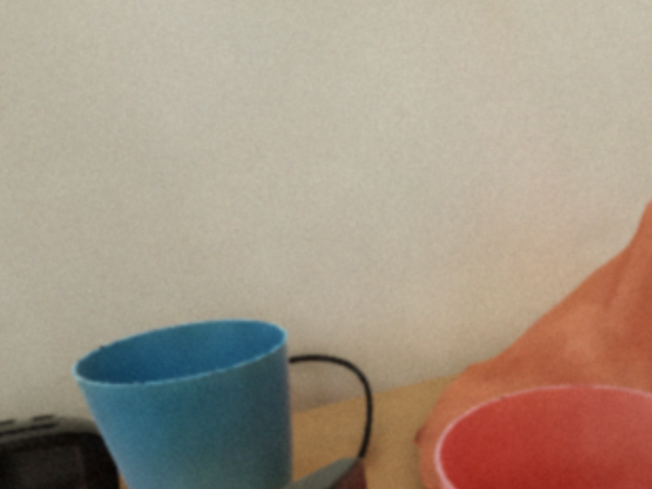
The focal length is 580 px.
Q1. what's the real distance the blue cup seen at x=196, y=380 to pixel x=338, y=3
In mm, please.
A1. About 251 mm

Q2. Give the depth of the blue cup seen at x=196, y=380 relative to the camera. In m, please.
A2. About 0.224 m

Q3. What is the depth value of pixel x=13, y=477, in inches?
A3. About 11.4 in

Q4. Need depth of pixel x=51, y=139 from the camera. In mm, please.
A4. About 359 mm

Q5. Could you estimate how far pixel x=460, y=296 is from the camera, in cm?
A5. About 42.4 cm

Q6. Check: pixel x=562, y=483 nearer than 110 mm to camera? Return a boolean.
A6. False

